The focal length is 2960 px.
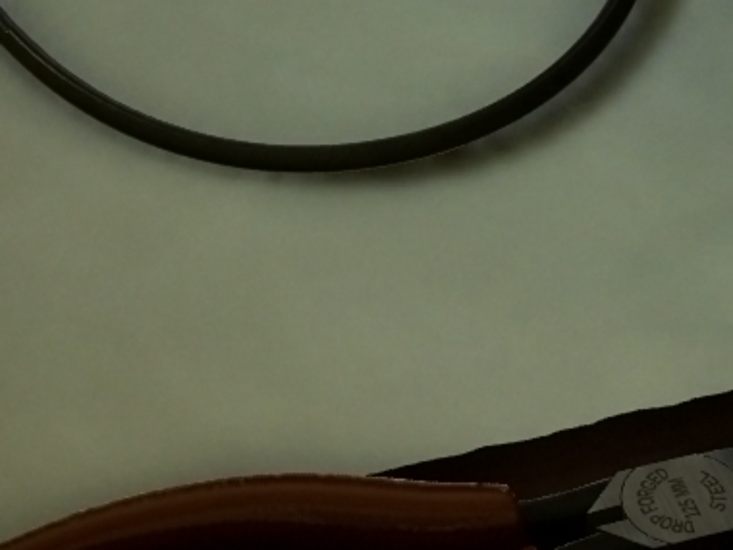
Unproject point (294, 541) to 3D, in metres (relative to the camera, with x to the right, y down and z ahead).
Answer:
(-0.009, 0.035, 0.388)

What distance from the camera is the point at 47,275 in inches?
17.04

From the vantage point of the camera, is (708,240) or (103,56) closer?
(708,240)

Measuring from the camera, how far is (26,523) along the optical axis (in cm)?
39.6

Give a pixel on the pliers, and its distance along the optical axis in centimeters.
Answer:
(467, 529), 38.4 centimeters

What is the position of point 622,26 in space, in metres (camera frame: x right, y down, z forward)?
(0.041, -0.040, 0.469)

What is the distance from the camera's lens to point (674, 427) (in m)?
0.412

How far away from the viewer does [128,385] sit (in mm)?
416

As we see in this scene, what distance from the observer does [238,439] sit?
40.7 centimetres

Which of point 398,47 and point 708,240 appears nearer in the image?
point 708,240

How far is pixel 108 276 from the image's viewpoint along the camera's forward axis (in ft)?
1.419

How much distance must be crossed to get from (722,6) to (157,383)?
0.124 m

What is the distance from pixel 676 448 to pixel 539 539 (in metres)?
0.033

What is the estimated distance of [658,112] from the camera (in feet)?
1.507

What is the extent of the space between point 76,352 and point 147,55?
69 millimetres

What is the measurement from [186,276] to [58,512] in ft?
0.162

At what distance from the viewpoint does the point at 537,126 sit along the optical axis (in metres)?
0.457
